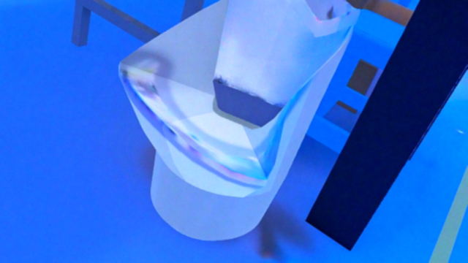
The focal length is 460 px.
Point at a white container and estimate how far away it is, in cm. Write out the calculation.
Position in the image: (294, 39)
Opposite edges: (130, 54), (304, 136)
Span in pixels = √((304 − 130)² + (136 − 54)²) = 192 px
Real span ≈ 38.8 cm
Depth = focal length × real span / span in pixels = 460 × 38.8 / 192 = 93.0 cm
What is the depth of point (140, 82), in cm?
83.4
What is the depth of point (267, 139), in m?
0.81
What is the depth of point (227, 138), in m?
0.84
